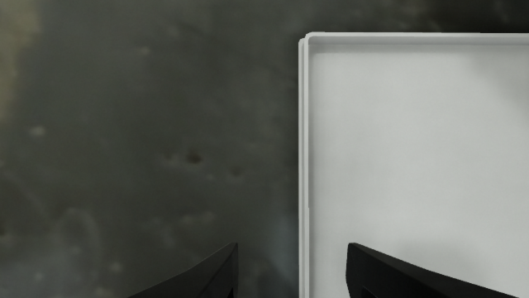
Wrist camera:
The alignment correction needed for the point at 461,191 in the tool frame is 7 cm to the right and 1 cm up.
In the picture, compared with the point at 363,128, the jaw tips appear lower.
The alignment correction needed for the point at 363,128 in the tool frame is 3 cm to the right and 4 cm up.
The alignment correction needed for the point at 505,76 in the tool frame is 9 cm to the right and 6 cm up.
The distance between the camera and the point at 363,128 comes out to 12 cm.
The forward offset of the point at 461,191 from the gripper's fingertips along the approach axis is 3 cm.
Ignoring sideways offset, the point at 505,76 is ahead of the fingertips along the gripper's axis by 4 cm.
